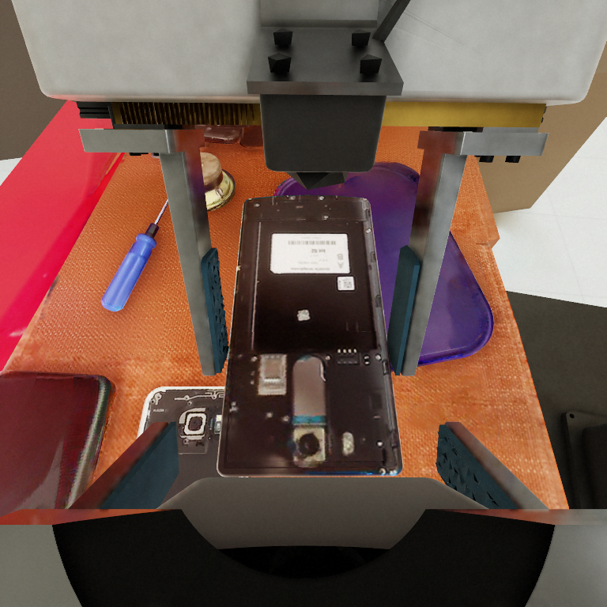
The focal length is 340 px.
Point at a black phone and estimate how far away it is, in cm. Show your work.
Pixel: (279, 384)
Opposite edges: (230, 335), (387, 335)
Size in the image = 387 - 230 = 157 px
Physical size ≈ 7.6 cm
Depth = focal length * physical size / size in the image = 340 * 7.6 / 157 = 16.5 cm
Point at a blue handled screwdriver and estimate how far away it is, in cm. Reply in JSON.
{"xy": [117, 292], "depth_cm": 24.7}
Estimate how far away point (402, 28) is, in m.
0.082
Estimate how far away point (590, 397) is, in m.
0.503
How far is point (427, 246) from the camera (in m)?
0.121
